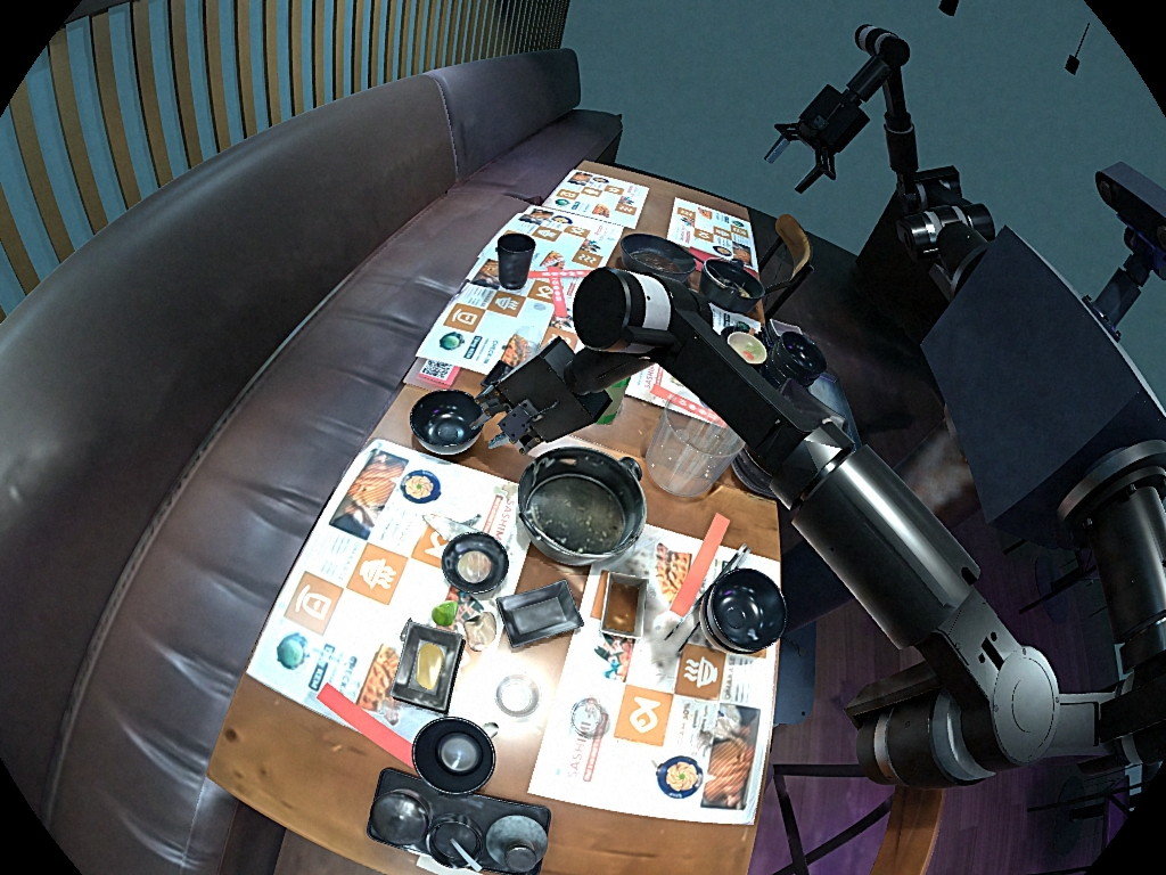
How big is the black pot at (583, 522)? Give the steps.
Real size ≈ 17.4 cm
Opposite edges: (519, 506), (646, 506)
Size in pixels = 646 - 519 = 127 px
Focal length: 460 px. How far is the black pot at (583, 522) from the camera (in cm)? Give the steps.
Depth = focal length × real size / size in pixels = 460 × 17.4 / 127 = 63.0 cm
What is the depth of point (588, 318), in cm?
31.7
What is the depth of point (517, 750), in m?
0.449
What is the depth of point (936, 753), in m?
0.167
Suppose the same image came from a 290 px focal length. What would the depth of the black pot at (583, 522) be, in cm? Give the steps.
Depth = focal length × real size / size in pixels = 290 × 17.4 / 127 = 39.7 cm
